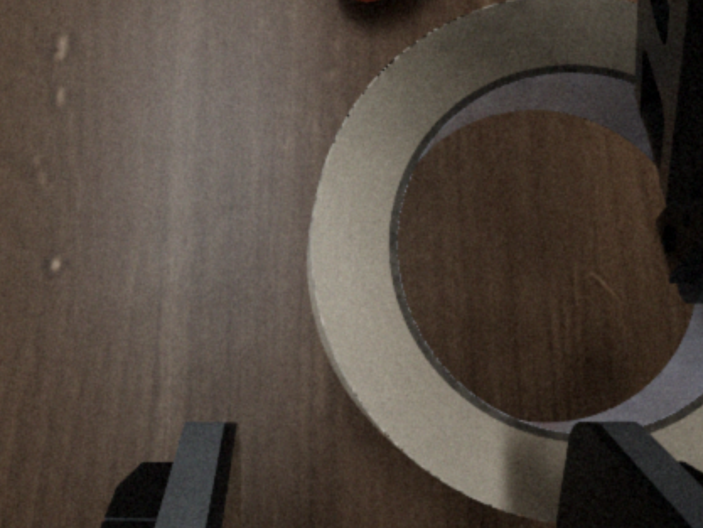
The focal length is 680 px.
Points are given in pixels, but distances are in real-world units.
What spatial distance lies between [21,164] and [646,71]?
0.762ft

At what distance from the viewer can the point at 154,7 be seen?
28.1 centimetres

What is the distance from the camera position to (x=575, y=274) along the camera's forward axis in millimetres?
283

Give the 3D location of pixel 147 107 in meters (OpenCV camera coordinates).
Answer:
(-0.084, -0.064, 0.274)

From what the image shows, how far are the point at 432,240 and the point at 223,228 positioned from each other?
0.084 meters

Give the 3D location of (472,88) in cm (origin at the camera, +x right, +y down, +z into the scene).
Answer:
(2.7, -3.9, 15.7)

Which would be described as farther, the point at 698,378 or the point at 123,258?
the point at 123,258

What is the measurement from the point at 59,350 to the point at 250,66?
0.138 meters

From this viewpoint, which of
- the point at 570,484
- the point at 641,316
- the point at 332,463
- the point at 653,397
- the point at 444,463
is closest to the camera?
the point at 570,484

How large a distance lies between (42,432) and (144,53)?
0.518 ft

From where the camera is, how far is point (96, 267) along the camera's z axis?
0.262 metres

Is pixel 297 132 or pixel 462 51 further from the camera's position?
pixel 297 132

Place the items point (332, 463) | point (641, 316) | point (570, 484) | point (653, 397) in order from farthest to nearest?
point (641, 316)
point (332, 463)
point (653, 397)
point (570, 484)

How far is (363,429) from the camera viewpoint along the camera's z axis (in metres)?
0.265

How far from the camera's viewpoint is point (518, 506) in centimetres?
14.6

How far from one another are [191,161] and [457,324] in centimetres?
12.5

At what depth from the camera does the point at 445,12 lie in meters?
0.294

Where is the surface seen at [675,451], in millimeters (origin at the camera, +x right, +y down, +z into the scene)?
(67, 39, 150)

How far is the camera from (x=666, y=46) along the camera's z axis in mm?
100

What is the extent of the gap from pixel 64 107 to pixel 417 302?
0.164m

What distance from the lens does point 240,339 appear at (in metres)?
0.265

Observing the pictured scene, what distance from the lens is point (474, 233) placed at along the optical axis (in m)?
0.281

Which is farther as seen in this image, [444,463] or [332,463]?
[332,463]
